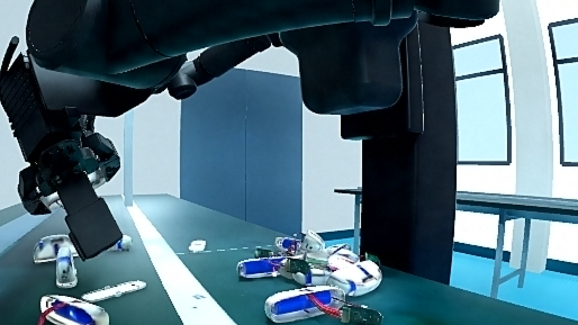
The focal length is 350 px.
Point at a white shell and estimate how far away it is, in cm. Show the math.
Location: (299, 301)
Edge pixels: (265, 302), (366, 307)
Size in the image = sqrt((366 - 265)**2 + (307 - 302)**2) = 101 px
Physical size ~ 10.8 cm
Distance from the camera = focal length * physical size / size in the image = 350 * 10.8 / 101 = 37.4 cm
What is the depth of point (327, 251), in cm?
57.9
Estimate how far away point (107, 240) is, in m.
0.282
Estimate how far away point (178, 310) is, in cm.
37.0
